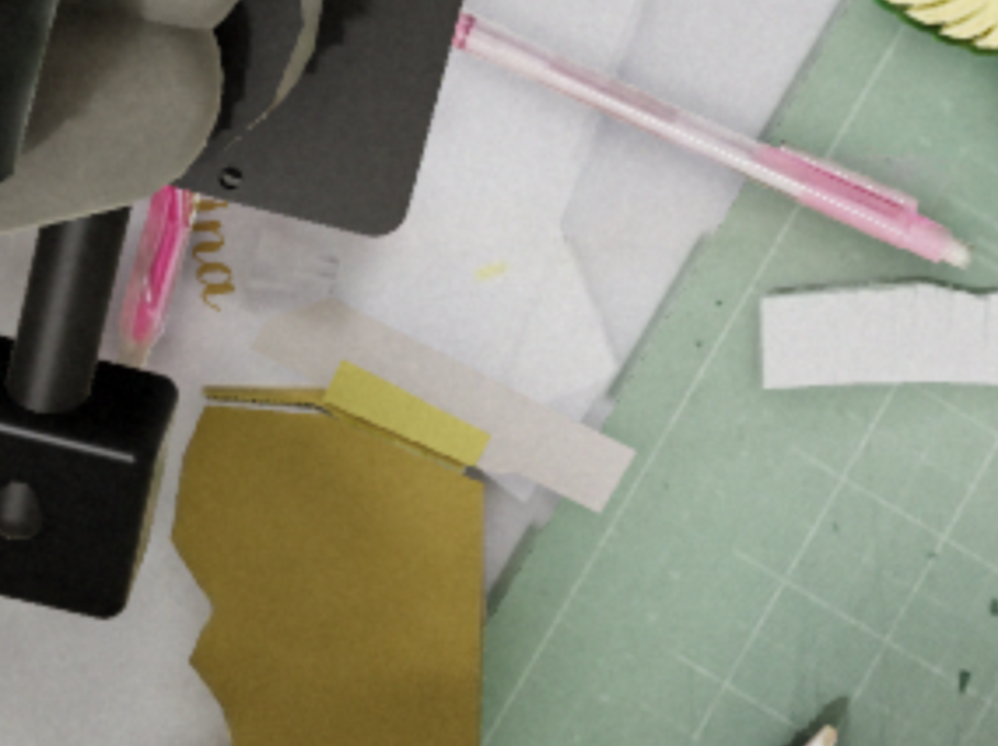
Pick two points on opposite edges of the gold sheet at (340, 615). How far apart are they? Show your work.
True size ≈ 5.9 cm
Endpoints: (210, 611), (486, 621)
Size in pixels = √((486 - 210)² + (621 - 611)²) = 276 px
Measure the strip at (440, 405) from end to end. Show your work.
True size ≈ 8.4 cm
Endpoints: (266, 318), (612, 491)
Size in pixels = √((612 - 266)² + (491 - 318)²) = 387 px
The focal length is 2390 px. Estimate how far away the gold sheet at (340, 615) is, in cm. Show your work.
Depth = focal length × true size / size in pixels = 2390 × 5.9 / 276 = 51.1 cm
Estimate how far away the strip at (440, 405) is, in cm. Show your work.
Depth = focal length × true size / size in pixels = 2390 × 8.4 / 387 = 51.9 cm
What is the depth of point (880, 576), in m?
0.52
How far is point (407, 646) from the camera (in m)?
0.51
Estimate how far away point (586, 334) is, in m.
0.53
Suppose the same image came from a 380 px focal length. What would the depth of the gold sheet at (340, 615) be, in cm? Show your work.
Depth = focal length × true size / size in pixels = 380 × 5.9 / 276 = 8.1 cm
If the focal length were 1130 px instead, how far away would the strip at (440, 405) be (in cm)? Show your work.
Depth = focal length × true size / size in pixels = 1130 × 8.4 / 387 = 24.5 cm
